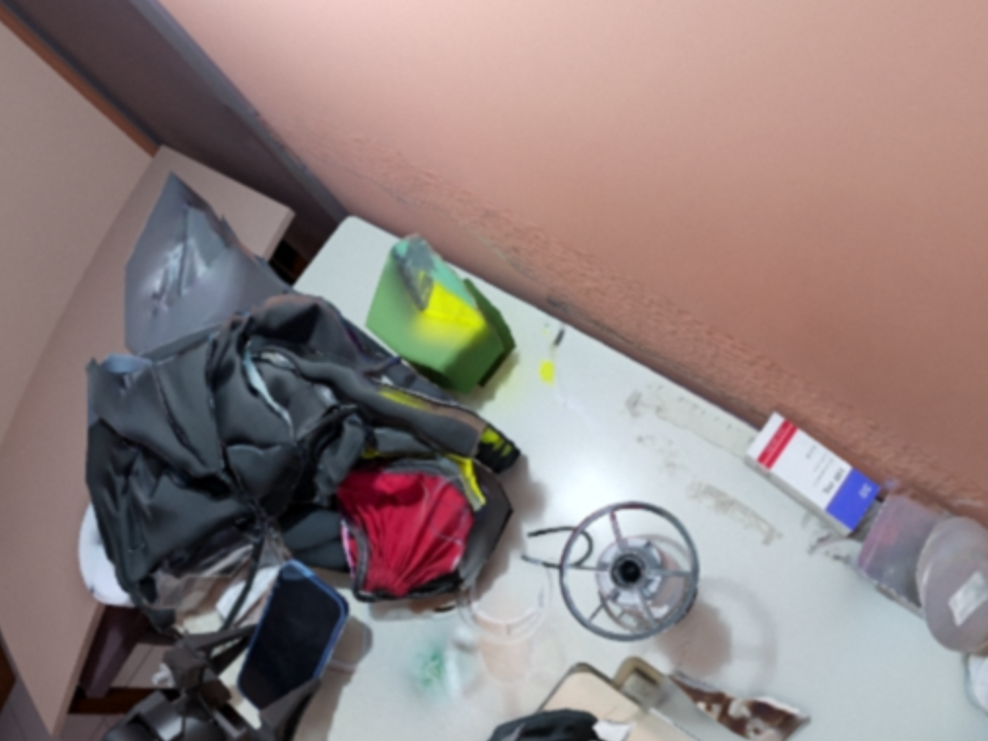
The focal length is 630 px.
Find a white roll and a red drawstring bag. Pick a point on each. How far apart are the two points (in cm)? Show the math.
White roll: at (983, 685), depth ≈ 31.9 cm
Red drawstring bag: at (439, 546), depth ≈ 50.5 cm
Offset across the image ≈ 42.5 cm
Depth offset = 50.5 - 31.9 = 18.6 cm
Distance = sqrt(offset across the image^2 + depth offset^2) = sqrt(42.5^2 + 18.6^2) = 46.4 cm
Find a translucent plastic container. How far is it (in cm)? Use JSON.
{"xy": [955, 580], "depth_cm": 30.7}
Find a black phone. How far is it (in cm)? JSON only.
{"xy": [279, 650], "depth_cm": 53.4}
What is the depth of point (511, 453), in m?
0.56
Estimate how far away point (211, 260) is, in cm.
65.2
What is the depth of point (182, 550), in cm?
53.3
